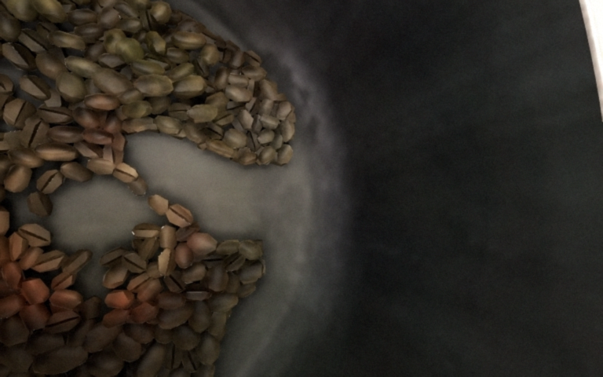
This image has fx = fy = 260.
From the camera, how far is point 62,322? Round it. -> 4 inches
At what distance from the camera does point 289,58 appear? Round it. -> 5 inches
Which of point 252,172 or point 393,192 is the shorter distance from the camera? -> point 393,192
Relative to the camera, is point 472,82 nearer than point 191,349? -> yes
How far back from the lens is point 215,223? Round it. -> 5 inches
I'd like to know the distance between point 215,223 and point 393,192. Round it. -> 3 inches
How far is point 472,82 from point 62,322? Round it. -> 6 inches
